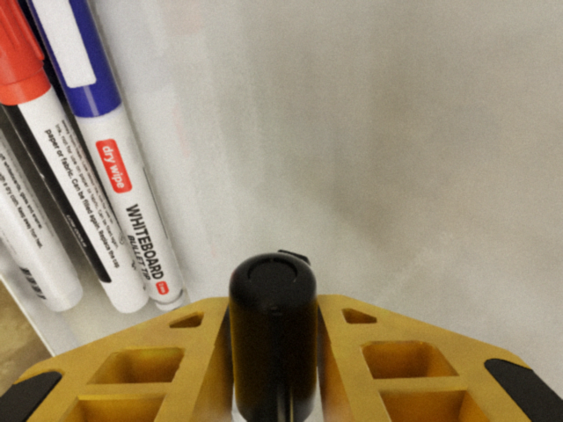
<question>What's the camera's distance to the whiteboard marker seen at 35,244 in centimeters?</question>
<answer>16 centimeters</answer>
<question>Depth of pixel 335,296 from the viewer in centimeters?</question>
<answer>9 centimeters</answer>
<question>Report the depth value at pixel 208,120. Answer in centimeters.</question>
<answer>14 centimeters</answer>
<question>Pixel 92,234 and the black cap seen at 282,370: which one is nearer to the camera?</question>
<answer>The black cap seen at 282,370</answer>
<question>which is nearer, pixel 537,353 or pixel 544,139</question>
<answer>Pixel 544,139</answer>
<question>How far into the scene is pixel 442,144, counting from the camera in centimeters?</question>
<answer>8 centimeters</answer>
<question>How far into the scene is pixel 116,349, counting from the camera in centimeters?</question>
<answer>7 centimeters</answer>
